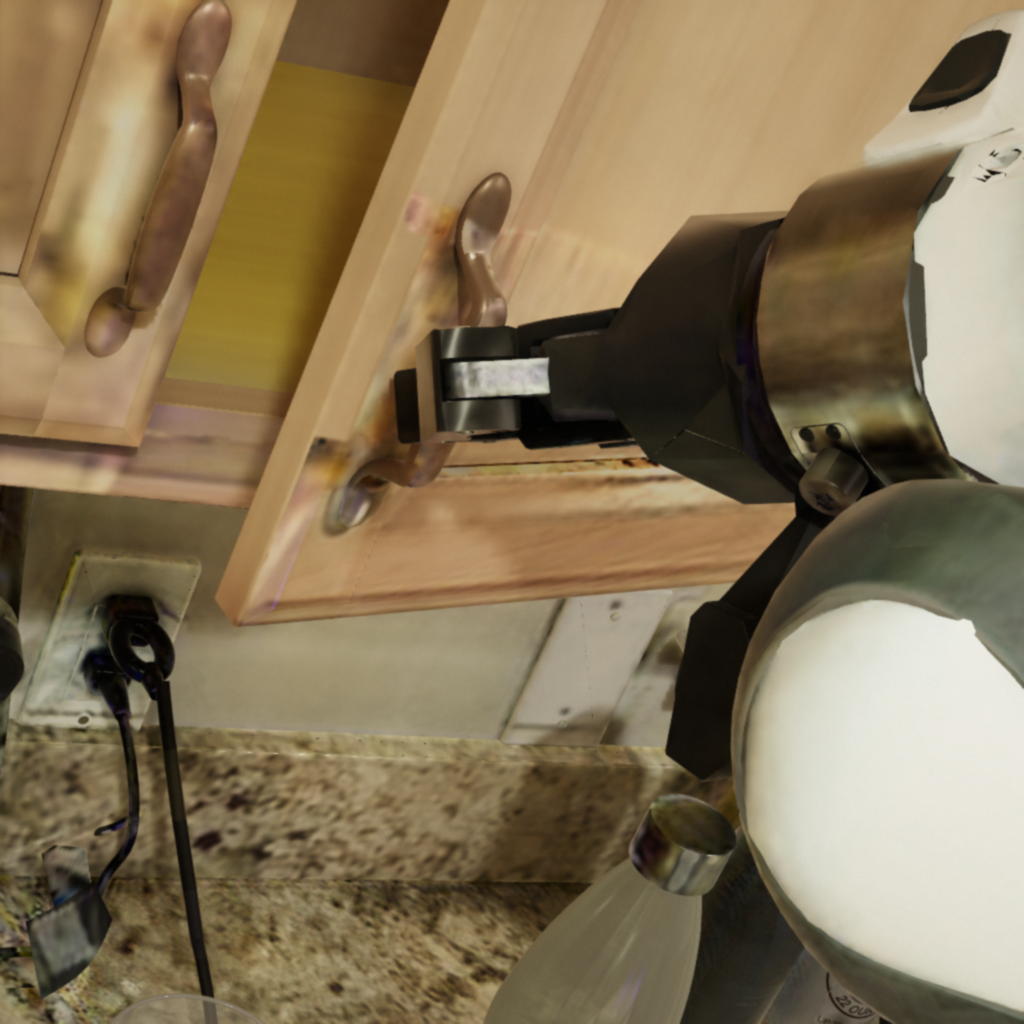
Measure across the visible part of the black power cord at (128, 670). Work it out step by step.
Real span ≈ 6.5 cm
Endpoints: (114, 716), (151, 598)
Apparent span = √((151 - 114)² + (716 - 598)²) = 124 px
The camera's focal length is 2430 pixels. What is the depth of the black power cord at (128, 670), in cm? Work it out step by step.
Depth = focal length × real span / apparent span = 2430 × 6.5 / 124 = 127.4 cm
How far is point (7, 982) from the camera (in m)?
1.29
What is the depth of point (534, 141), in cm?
70.0
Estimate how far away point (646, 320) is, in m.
0.60
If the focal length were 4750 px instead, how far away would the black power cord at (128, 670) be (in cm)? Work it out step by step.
Depth = focal length × real span / apparent span = 4750 × 6.5 / 124 = 249.0 cm
